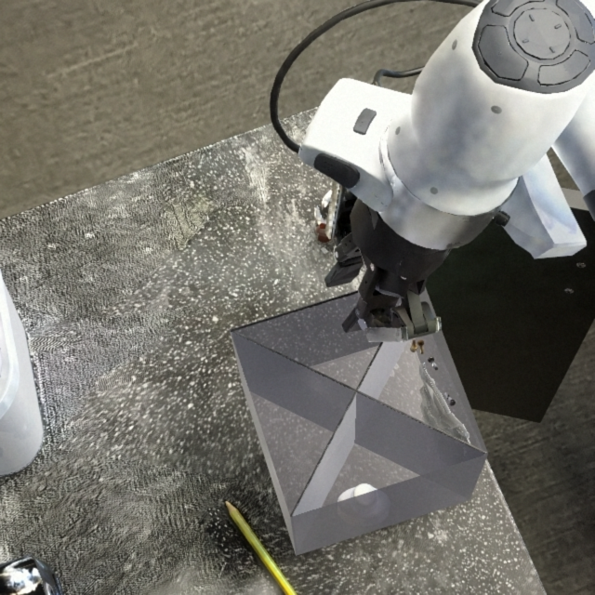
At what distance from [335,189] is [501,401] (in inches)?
37.68

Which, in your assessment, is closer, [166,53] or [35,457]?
[35,457]

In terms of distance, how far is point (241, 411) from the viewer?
1209 mm

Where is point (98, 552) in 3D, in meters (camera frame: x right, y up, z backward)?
(-0.163, -0.209, -1.171)

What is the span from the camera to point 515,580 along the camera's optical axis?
3.791 feet

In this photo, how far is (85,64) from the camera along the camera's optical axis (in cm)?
229.6

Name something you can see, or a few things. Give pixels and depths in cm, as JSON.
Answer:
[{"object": "yellow pencil", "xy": [271, 561], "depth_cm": 115.8}]

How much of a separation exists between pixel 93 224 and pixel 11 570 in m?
0.337

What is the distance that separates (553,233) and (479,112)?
0.175m

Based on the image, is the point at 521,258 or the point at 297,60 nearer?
the point at 521,258

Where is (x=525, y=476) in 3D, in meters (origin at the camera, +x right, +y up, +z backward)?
(0.328, -0.257, -2.057)

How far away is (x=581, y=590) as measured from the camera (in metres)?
2.001

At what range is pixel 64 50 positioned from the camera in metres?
2.306

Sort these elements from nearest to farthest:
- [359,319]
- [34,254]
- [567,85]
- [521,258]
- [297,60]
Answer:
[567,85] → [359,319] → [34,254] → [521,258] → [297,60]

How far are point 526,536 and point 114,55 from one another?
39.16 inches

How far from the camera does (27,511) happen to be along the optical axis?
1184 millimetres

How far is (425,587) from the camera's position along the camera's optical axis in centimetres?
115.6

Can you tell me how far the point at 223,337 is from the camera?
1.231 metres
